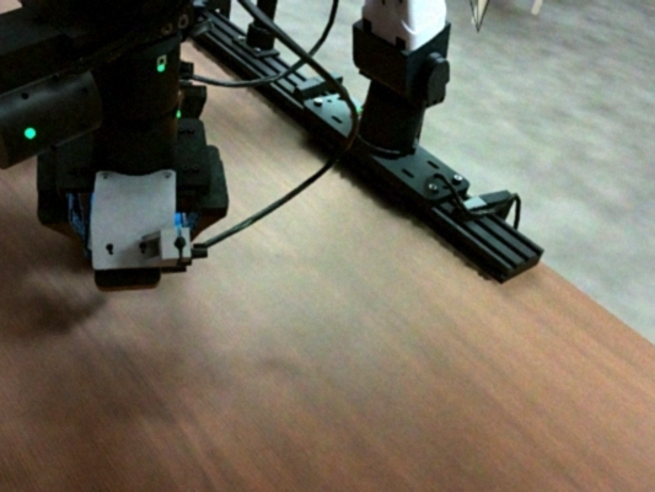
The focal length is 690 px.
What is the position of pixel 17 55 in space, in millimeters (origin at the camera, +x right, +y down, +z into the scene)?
(-155, -95, 348)

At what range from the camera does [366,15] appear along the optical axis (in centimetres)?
61.4

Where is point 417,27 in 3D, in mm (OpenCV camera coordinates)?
(77, -187, 593)

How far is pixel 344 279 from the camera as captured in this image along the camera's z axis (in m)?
0.598

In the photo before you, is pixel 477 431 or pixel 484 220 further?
pixel 484 220

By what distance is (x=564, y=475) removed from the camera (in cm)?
48.3

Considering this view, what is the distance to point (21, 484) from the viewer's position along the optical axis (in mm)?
401

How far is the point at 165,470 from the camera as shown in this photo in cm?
42.6

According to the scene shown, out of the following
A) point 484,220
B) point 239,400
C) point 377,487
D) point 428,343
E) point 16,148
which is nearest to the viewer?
point 16,148

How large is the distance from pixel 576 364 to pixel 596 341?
0.139 feet

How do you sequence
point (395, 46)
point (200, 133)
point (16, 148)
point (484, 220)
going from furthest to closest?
1. point (484, 220)
2. point (395, 46)
3. point (200, 133)
4. point (16, 148)

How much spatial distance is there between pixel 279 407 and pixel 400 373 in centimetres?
10.1

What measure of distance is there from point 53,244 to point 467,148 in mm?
2019

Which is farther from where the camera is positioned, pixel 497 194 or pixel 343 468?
pixel 497 194

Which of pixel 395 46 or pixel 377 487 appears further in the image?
pixel 395 46

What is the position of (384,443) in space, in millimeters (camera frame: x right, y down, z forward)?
(39, 135, 473)

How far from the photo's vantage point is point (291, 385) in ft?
1.628

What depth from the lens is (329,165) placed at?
1.698 feet

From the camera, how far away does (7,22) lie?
0.361 metres

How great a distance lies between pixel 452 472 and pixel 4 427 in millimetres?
289

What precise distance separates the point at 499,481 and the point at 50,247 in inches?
15.10

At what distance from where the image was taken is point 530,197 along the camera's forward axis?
7.355 feet

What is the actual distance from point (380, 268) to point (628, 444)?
0.799 ft
